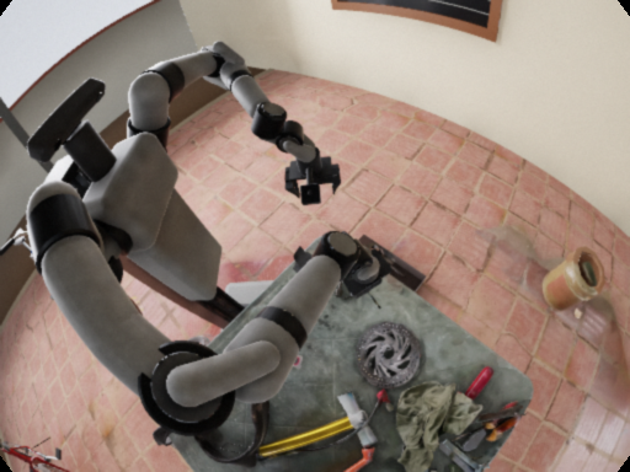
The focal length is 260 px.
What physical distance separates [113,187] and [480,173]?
6.944 ft

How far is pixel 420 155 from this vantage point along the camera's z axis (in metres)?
1.88

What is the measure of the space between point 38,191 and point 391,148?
6.920 ft

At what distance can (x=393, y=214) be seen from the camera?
1.63m

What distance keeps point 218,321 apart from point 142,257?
0.59 meters

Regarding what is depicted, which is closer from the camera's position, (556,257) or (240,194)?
(556,257)

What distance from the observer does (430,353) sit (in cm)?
56.0

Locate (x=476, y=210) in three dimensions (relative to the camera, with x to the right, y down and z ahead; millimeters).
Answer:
(1080, -168, 1534)

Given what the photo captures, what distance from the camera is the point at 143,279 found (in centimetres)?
60.4

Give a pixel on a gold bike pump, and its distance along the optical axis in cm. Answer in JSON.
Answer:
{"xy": [347, 403], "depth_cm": 51.2}

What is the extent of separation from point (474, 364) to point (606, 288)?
172.0 centimetres

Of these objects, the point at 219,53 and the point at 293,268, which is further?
the point at 293,268

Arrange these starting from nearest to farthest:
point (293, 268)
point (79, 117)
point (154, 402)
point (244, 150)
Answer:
point (154, 402)
point (79, 117)
point (293, 268)
point (244, 150)

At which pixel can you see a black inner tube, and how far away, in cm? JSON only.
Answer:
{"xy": [260, 423], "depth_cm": 48.3}

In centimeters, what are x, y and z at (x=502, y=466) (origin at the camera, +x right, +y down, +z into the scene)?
(94.1, 115.7, 71.4)

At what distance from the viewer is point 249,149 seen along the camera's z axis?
88.20 inches

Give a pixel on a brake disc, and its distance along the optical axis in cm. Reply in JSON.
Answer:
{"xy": [361, 357], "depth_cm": 58.6}

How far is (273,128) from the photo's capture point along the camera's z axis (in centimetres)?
48.4

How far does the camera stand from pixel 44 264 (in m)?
0.16

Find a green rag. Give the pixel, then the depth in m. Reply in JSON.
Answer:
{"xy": [448, 413], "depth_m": 0.429}

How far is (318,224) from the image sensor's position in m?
1.68
